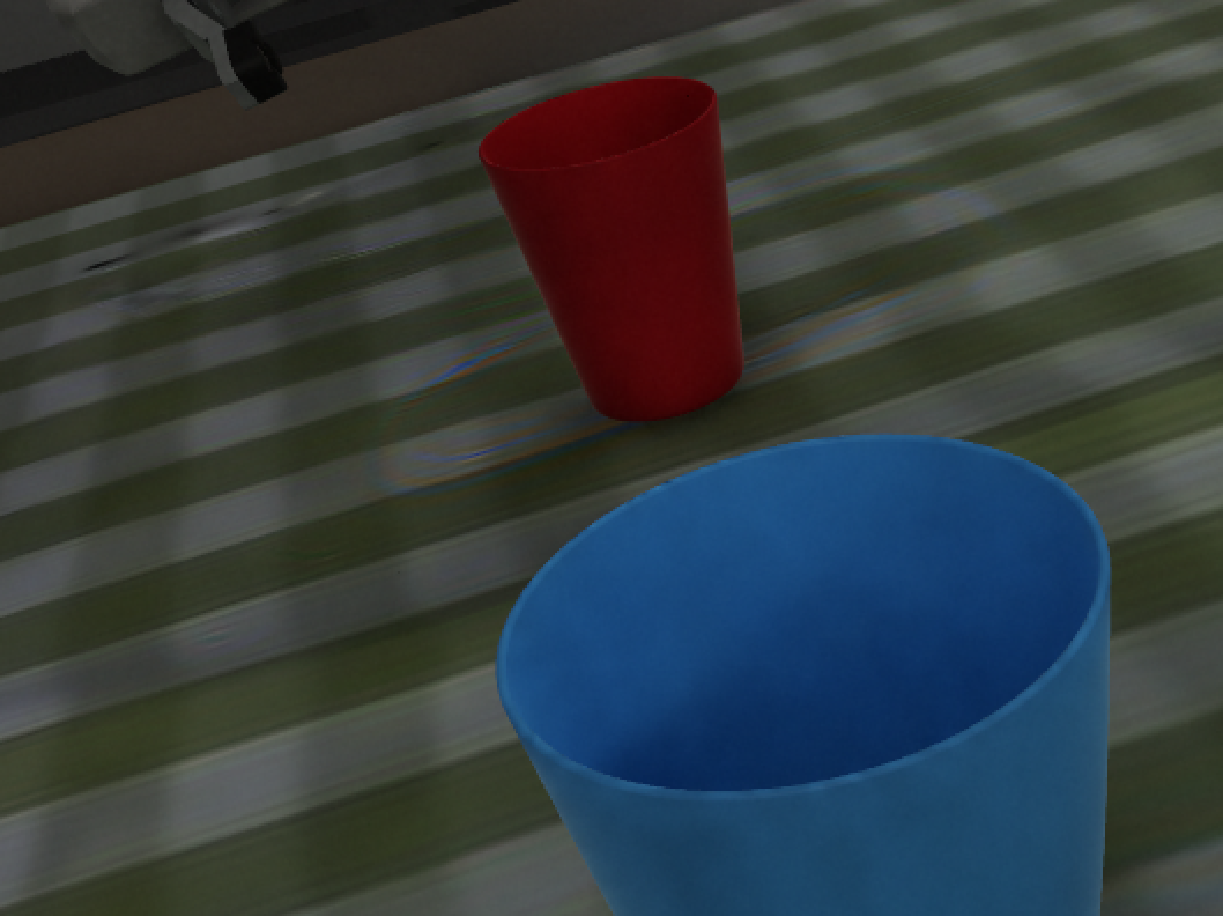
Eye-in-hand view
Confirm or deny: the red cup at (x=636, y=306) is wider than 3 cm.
Yes
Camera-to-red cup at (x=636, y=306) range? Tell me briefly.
About 47.6 cm from the camera.
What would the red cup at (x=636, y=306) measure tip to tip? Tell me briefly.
close to 9.7 cm
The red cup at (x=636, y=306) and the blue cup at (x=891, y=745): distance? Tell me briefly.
Close to 24.4 cm.
